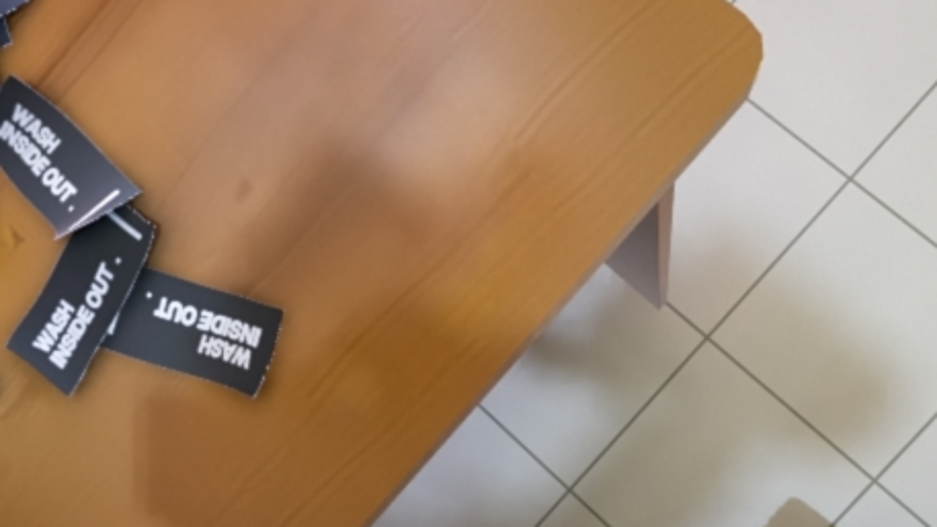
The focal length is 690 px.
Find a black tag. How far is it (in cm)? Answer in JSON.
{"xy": [189, 314], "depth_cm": 30.1}
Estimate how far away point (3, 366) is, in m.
0.317
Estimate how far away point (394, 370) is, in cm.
28.6
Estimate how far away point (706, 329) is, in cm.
99.3
